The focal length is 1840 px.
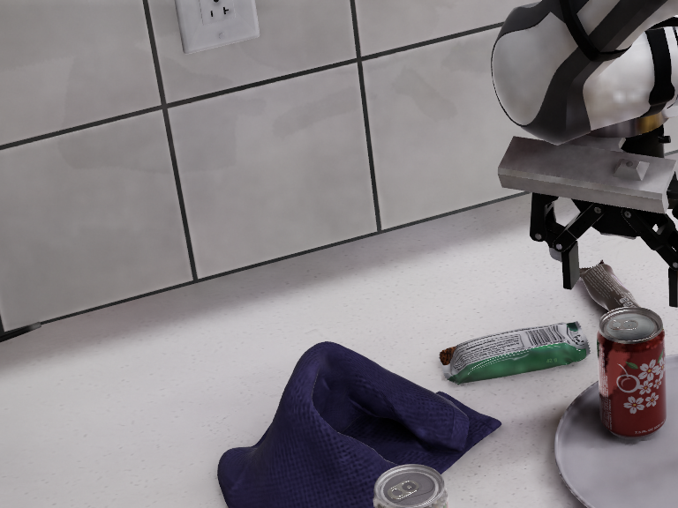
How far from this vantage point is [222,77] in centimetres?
179.6

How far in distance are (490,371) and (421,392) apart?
0.11 m

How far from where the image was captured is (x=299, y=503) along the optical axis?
4.912ft

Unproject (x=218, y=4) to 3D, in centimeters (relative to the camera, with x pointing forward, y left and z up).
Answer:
(175.2, 11.5, 23.7)

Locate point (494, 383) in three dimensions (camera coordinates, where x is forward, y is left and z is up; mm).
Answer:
(1687, -143, -118)

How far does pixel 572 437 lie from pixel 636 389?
78mm

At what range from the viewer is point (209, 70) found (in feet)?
5.87

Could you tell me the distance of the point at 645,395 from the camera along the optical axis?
1.55 meters

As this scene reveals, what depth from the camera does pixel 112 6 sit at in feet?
5.66

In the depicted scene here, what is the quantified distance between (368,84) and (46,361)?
0.42 m

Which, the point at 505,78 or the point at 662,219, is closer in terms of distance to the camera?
the point at 505,78

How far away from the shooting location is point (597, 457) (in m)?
1.57

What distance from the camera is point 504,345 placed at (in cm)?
169.2

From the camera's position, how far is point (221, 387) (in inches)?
68.10

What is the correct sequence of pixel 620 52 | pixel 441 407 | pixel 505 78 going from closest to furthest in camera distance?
pixel 620 52 → pixel 505 78 → pixel 441 407

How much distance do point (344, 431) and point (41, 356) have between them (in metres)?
0.36

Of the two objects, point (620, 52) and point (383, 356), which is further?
point (383, 356)
